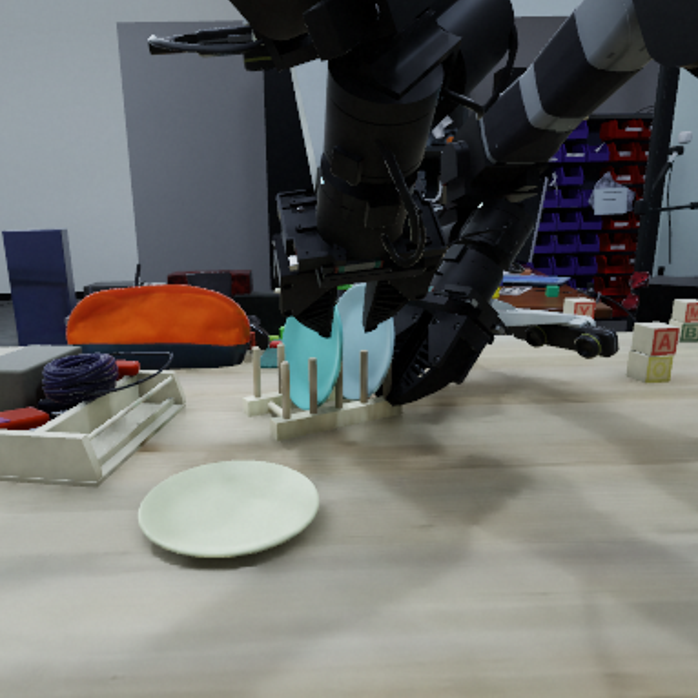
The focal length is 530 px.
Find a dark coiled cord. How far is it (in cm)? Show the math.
Location: (59, 370)
Edge pixels: (104, 353), (111, 392)
Apparent size = √((111 − 104)² + (392 − 353)²) = 40 px
Actual size ≈ 3.6 cm
Distance = focal length × actual size / apparent size = 530 × 3.6 / 40 = 47.7 cm
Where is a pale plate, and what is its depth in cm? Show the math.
Location: (234, 525)
Edge pixels: (138, 509), (318, 509)
Apparent size = 318 − 138 = 180 px
Actual size ≈ 11.3 cm
Distance = focal length × actual size / apparent size = 530 × 11.3 / 180 = 33.3 cm
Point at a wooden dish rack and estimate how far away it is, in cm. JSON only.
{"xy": [361, 410], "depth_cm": 48.6}
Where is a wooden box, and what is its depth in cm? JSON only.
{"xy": [108, 438], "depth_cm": 45.6}
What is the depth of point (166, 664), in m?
0.23
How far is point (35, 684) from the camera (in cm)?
22.0
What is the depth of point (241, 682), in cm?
21.9
